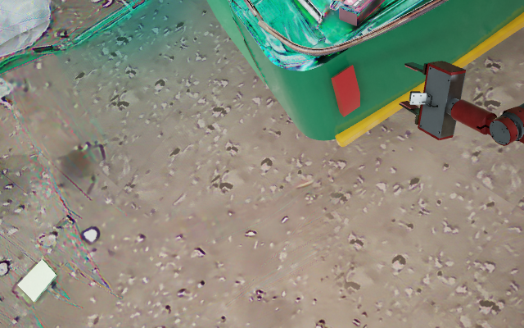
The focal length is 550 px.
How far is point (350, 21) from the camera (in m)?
1.622
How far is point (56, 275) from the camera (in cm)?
258.9
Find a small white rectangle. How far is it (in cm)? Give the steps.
Position in the image: (51, 274)
Edges: (26, 293), (50, 267)
Size in pixels = sqrt((50 - 26)^2 + (293 - 267)^2) = 35 px
Physical size ≈ 16.4 cm
Distance = focal length * physical size / size in pixels = 550 * 16.4 / 35 = 257.7 cm
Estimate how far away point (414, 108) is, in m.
1.315
